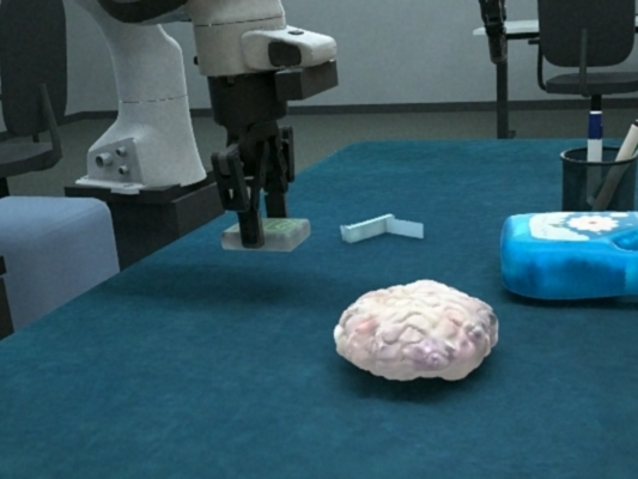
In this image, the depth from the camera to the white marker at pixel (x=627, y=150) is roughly 35.4 inches.
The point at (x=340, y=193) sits 49.9 inches from the camera.
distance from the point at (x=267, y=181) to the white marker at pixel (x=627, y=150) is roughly 15.6 inches
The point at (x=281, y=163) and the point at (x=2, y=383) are 13.2 inches apart.
